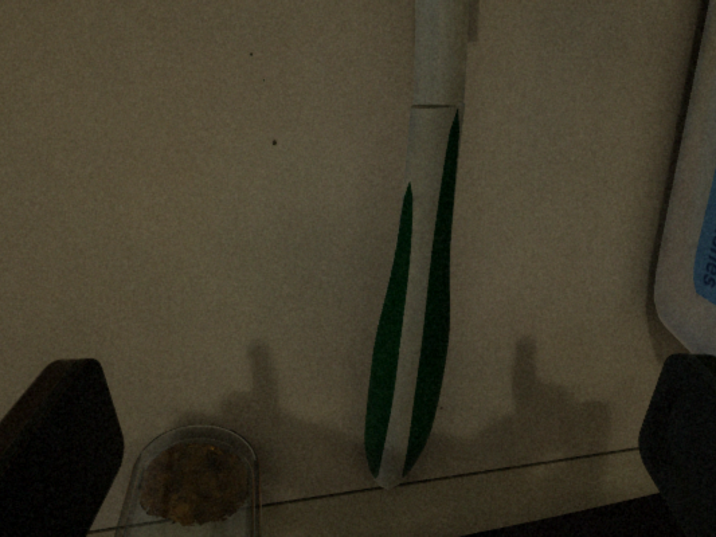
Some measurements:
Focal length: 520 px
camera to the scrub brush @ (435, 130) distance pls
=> 0.11 meters
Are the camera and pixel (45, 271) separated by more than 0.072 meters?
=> yes
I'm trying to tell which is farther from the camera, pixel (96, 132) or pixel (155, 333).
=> pixel (155, 333)
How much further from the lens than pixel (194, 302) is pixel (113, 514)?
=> 0.03 meters
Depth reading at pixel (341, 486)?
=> 0.22 meters
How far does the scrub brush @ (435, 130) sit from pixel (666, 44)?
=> 0.11 meters
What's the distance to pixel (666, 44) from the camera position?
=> 0.17 meters
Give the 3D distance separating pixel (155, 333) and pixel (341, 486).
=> 0.10 meters
